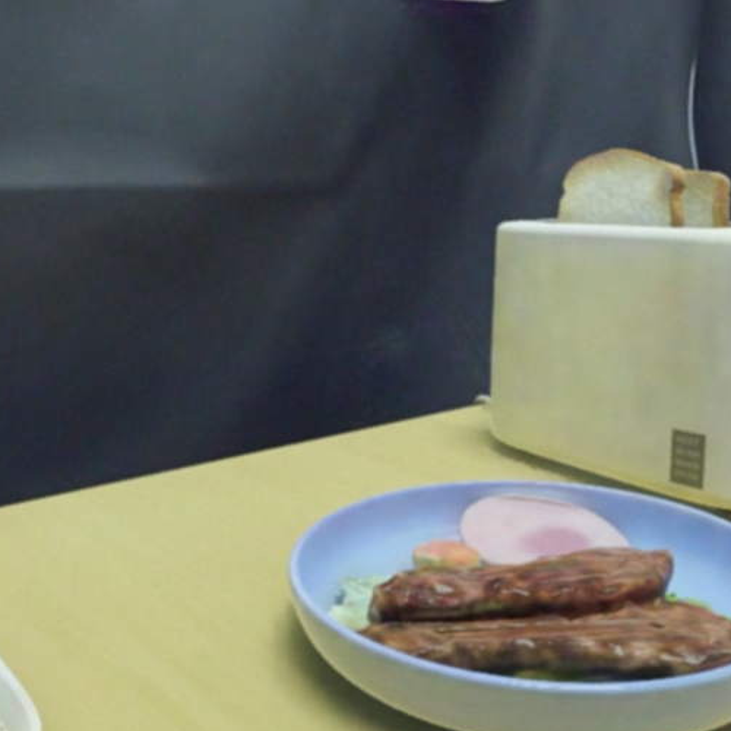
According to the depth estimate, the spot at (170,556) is 50 centimeters from the camera.
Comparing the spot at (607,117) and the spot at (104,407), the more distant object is the spot at (607,117).
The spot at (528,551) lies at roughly 46 centimeters from the camera.
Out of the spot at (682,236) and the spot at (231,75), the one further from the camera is the spot at (231,75).
